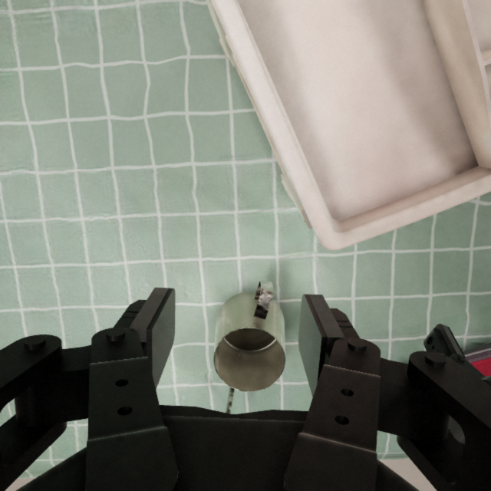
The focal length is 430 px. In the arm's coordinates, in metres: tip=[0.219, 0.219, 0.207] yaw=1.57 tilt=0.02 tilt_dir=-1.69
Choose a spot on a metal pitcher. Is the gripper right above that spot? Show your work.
Metal pitcher: pixel (253, 337)
Where the gripper would land: (248, 204)
Offset right in the picture: about 0.012 m
Offset up in the picture: about -0.141 m
Picture right, in the arm's axes = (cos(yaw), sin(yaw)) = (cos(1.57), sin(1.57)) = (0.001, 1.000)
Picture up, in the arm's axes = (-sin(yaw), cos(yaw)) = (-1.000, 0.001)
Move = offset right * picture right + offset up * picture up = 0.012 * (0.001, 1.000) + (-0.141) * (-1.000, 0.001) = (0.141, 0.012) m
Target = tip + move = (0.219, 0.219) + (0.141, 0.012) = (0.360, 0.231) m
Distance to move = sqrt(0.141^2 + 0.012^2) = 0.142 m
Lined up (within 0.02 m)? 0.142 >= 0.02, so no
